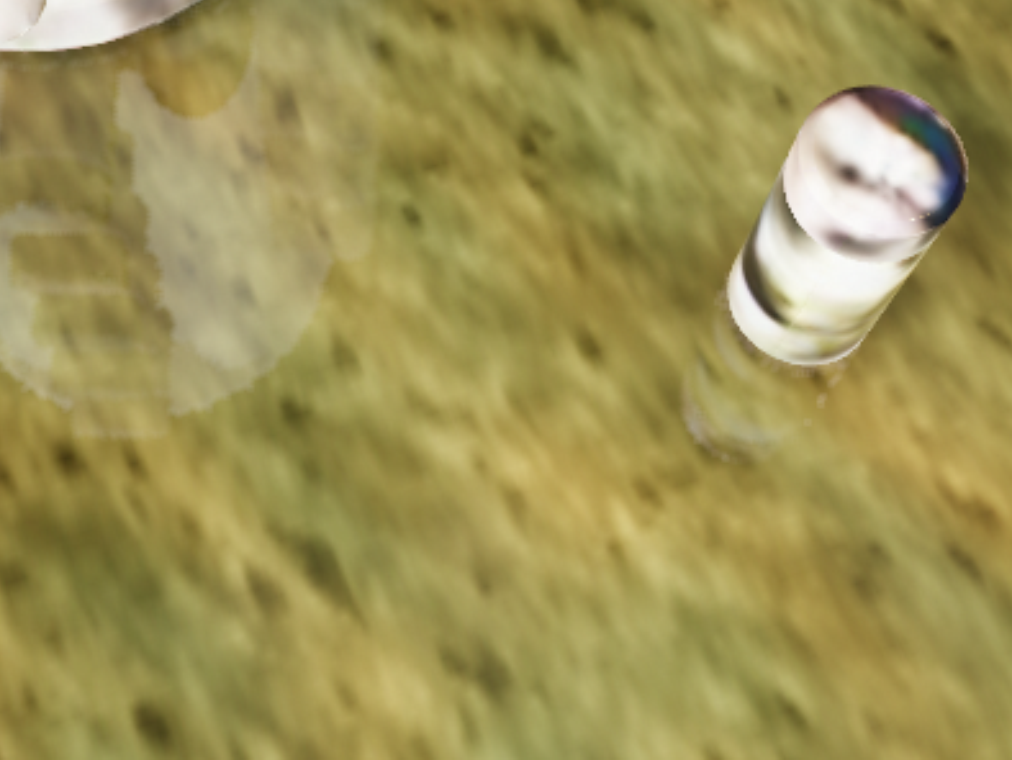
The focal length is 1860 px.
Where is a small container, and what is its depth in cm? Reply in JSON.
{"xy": [907, 168], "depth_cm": 46.6}
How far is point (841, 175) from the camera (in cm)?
46.6
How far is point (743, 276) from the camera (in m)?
0.53
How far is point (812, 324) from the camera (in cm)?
51.6
